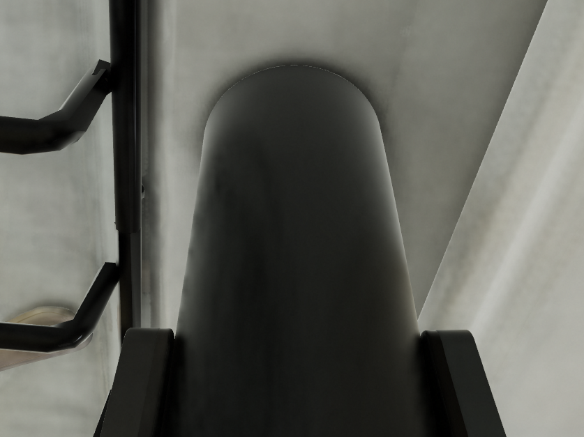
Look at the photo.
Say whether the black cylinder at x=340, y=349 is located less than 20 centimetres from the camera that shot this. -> Yes
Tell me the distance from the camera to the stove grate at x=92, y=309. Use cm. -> The depth is 16.0 centimetres.
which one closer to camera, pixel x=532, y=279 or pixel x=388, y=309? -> The closer one is pixel x=388, y=309.
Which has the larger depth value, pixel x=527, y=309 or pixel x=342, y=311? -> Farther: pixel x=527, y=309
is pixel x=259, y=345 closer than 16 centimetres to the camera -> Yes
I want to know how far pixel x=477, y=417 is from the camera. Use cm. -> It's about 8.1 centimetres away.
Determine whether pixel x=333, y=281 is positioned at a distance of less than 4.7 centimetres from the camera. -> No
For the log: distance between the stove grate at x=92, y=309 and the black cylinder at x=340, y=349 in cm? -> My estimate is 10.0 centimetres.
